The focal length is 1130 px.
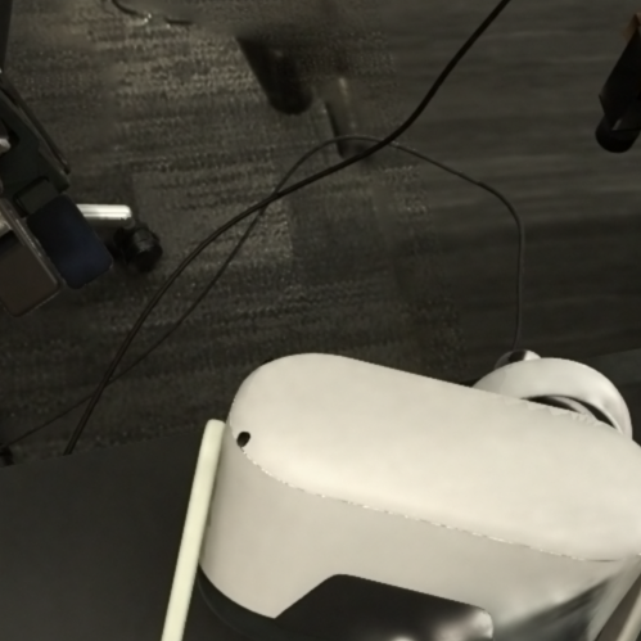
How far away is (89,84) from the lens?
1.685 meters

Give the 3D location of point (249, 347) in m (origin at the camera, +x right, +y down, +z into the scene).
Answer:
(-0.096, 0.037, 1.527)

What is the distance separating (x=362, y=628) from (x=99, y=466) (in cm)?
24.9

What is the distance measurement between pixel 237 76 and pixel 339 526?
1377 millimetres

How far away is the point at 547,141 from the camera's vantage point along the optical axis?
1755 mm

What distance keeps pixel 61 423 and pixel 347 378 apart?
1027 mm

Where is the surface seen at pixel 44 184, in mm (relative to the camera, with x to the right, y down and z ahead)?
(-118, -58, 482)

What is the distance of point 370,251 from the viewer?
1.623 metres

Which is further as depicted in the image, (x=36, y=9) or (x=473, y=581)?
(x=36, y=9)

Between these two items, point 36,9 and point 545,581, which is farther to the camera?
point 36,9

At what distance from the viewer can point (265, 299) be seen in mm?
1563

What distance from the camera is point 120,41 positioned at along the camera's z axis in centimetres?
172.8

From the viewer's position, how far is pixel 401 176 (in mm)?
1688

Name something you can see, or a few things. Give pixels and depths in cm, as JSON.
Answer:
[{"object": "headset", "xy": [412, 577], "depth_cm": 44.3}]

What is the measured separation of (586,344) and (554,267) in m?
0.126

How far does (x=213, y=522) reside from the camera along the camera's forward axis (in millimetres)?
462

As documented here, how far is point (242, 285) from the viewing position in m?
1.568
